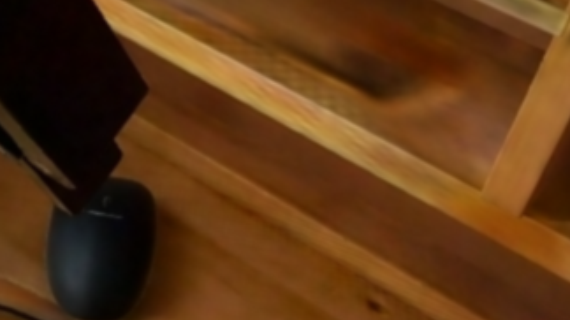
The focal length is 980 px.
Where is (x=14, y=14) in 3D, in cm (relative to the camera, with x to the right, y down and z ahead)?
(-4.6, -2.5, 16.5)

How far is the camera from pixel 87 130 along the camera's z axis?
19.4 centimetres

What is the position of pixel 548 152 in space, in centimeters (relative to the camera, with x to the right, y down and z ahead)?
(9.6, -0.3, 37.4)

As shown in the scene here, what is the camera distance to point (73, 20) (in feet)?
0.583

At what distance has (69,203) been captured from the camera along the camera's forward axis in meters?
0.246

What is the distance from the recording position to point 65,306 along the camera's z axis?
19.74 inches

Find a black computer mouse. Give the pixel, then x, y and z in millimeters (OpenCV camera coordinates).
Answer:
[111, 261], at (-90, 53, 505)

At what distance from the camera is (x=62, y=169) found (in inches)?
7.57

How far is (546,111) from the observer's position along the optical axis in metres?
0.368

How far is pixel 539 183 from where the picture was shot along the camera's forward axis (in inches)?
15.14

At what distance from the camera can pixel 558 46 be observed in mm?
355
